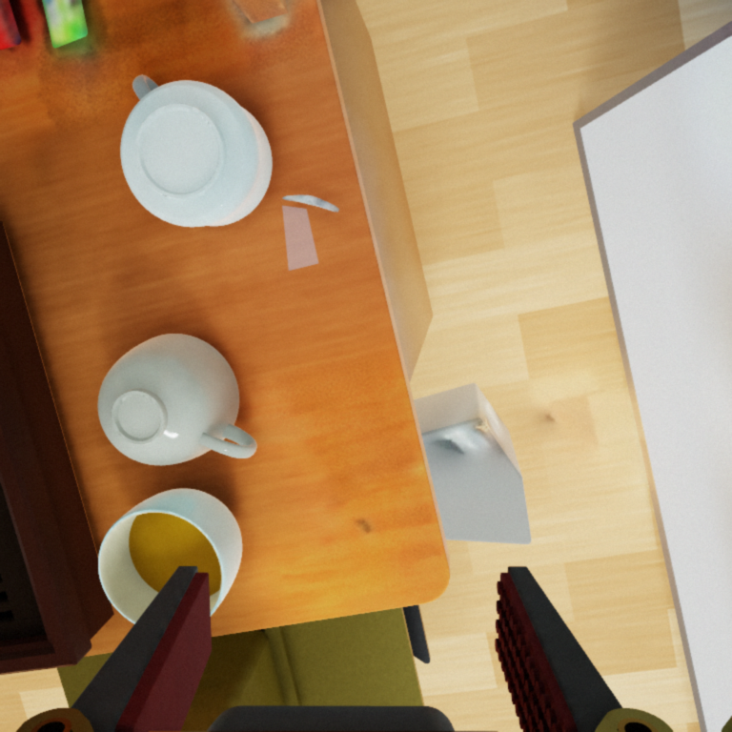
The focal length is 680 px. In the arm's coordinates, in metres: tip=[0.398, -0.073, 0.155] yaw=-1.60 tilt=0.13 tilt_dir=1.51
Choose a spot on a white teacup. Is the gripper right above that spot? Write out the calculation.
White teacup: pixel (193, 132)
Where the gripper would land: (403, 428)
Offset right in the picture ~ -0.087 m
Offset up in the picture ~ 0.139 m
Picture right, in the arm's axes = (cos(yaw), sin(yaw)) = (cos(-1.60), sin(-1.60)) = (-0.029, -1.000)
Picture up, in the arm's axes = (-sin(yaw), cos(yaw)) = (1.000, -0.029)
Move = offset right * picture right + offset up * picture up = -0.087 * (-0.029, -1.000) + 0.139 * (1.000, -0.029) = (0.142, 0.083) m
Target = tip + move = (0.398, -0.073) + (0.142, 0.083) = (0.540, 0.010) m
Length of the move = sqrt(0.142**2 + 0.083**2) = 0.164 m
Lined up (within 0.02 m)? 0.164 >= 0.02, so no
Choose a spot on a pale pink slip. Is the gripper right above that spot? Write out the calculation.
Pale pink slip: pixel (298, 226)
Where the gripper would land: (403, 428)
Offset right in the picture ~ -0.050 m
Offset up in the picture ~ 0.100 m
Picture right, in the arm's axes = (cos(yaw), sin(yaw)) = (cos(-1.60), sin(-1.60)) = (-0.029, -1.000)
Picture up, in the arm's axes = (-sin(yaw), cos(yaw)) = (1.000, -0.029)
Move = offset right * picture right + offset up * picture up = -0.050 * (-0.029, -1.000) + 0.100 * (1.000, -0.029) = (0.101, 0.047) m
Target = tip + move = (0.398, -0.073) + (0.101, 0.047) = (0.499, -0.026) m
Length of the move = sqrt(0.101**2 + 0.047**2) = 0.111 m
Lined up (within 0.02 m)? 0.111 >= 0.02, so no
